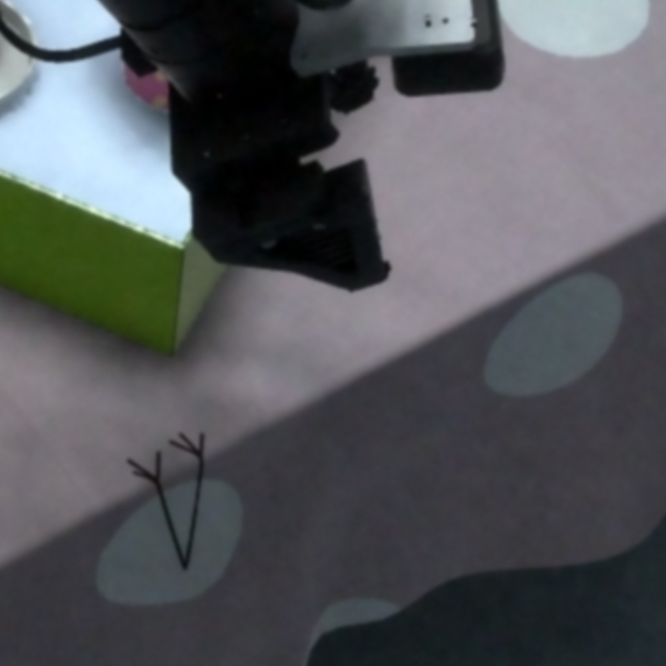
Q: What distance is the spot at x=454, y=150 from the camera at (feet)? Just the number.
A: 6.9
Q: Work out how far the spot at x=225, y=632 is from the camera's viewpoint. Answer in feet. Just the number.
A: 6.8
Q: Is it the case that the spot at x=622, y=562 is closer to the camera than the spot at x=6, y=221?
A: no
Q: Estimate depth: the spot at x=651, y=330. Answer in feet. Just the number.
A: 7.0
